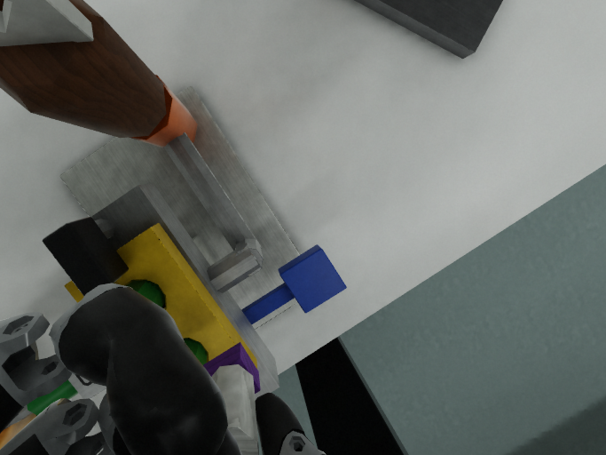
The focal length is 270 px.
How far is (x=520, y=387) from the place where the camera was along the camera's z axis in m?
1.394

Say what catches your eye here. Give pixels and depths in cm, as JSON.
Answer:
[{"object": "grey base fixture", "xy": [252, 280], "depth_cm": 24.6}]

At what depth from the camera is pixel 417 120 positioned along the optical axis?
0.863 feet

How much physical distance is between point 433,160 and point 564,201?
1281 millimetres

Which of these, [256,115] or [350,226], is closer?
[256,115]

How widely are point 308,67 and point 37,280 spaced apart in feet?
1.044

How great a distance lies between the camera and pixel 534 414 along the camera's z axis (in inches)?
56.57

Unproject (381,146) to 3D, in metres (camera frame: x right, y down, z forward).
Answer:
(0.064, -0.078, 0.260)

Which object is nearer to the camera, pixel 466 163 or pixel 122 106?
pixel 122 106

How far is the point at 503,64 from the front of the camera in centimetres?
27.0

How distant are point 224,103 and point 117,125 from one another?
0.475ft

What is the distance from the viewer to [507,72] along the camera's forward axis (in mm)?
273

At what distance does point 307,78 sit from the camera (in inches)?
9.10

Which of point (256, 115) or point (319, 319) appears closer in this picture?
point (256, 115)

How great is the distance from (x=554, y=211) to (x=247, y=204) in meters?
1.401

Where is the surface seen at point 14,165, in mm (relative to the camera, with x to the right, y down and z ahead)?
(-260, -56, 184)

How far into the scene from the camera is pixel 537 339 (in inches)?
53.55

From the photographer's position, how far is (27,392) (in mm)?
36
